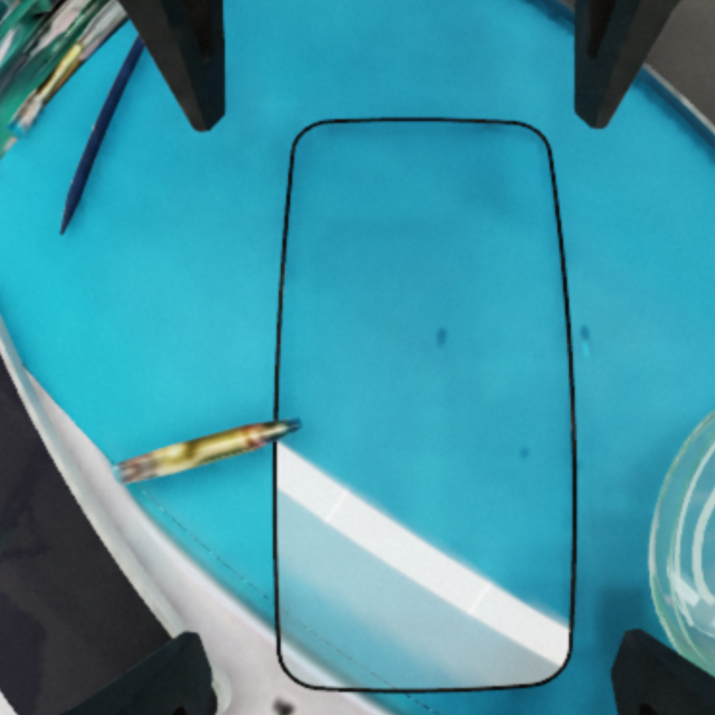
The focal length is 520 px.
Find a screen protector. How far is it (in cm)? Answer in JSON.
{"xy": [452, 487], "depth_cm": 11.7}
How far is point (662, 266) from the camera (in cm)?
12.7
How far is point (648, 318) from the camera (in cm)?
12.5
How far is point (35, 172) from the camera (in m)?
0.13
